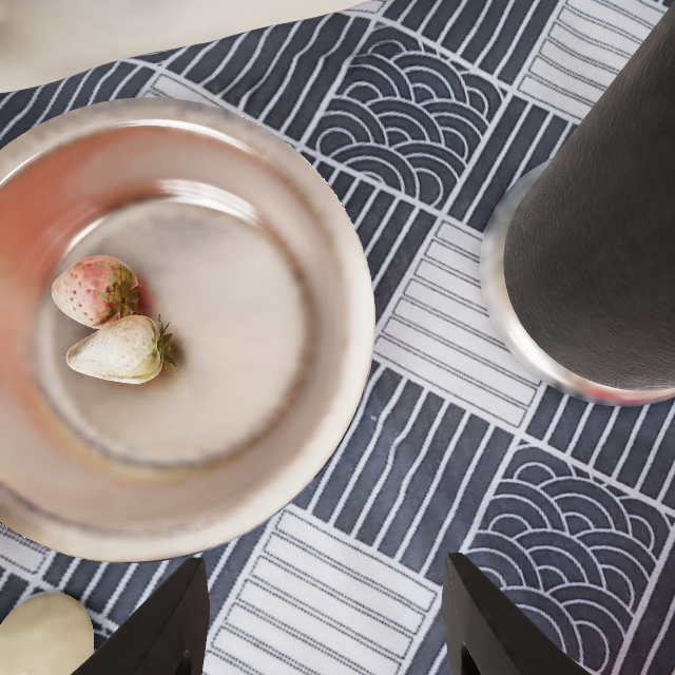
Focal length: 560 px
the white strawberry at pixel x=140, y=350 depth value (cm)	22.6
farther-by point x=449, y=55 vs the pink strawberry at pixel x=100, y=300 (cm)	4.7
depth reading for point x=72, y=523 (cm)	20.0
Euclidean point x=65, y=601–the white strawberry at pixel x=140, y=350 (cm)	10.9
distance from camera to point x=587, y=345 (cm)	20.8
camera proximity point x=657, y=264 vs point x=65, y=601	point x=657, y=264
distant one of point x=483, y=636, point x=248, y=143	point x=248, y=143
